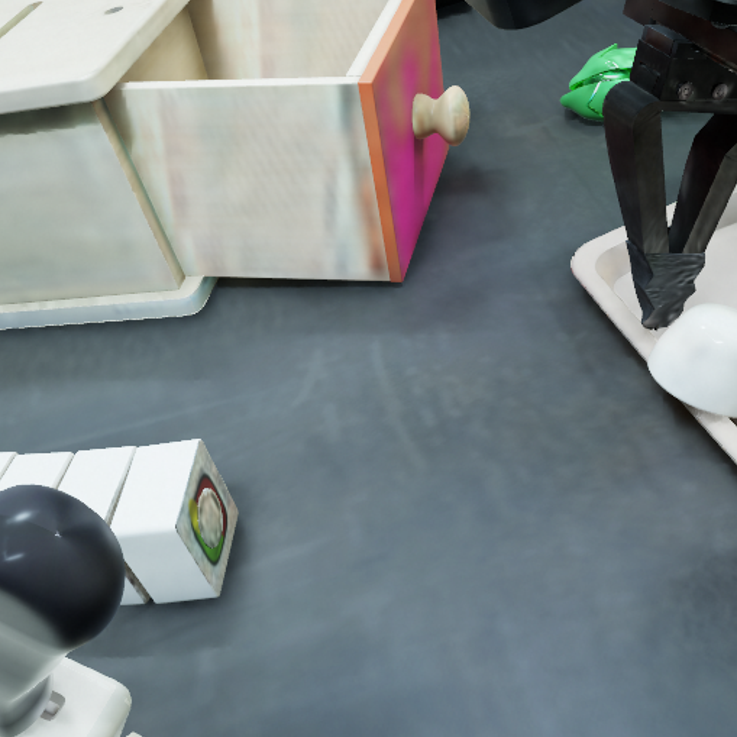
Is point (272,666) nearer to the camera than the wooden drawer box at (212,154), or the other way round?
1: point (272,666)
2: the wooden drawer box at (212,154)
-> 1
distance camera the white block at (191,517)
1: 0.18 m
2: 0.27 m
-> 2
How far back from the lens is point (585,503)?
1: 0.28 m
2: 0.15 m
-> 1
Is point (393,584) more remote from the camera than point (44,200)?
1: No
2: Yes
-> 1
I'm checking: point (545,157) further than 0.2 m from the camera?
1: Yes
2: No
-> 1
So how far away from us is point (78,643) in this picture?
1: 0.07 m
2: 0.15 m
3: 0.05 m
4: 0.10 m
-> 4
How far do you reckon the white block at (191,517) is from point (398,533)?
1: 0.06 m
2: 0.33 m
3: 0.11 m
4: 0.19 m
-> 1
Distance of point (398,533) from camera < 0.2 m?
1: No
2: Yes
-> 1
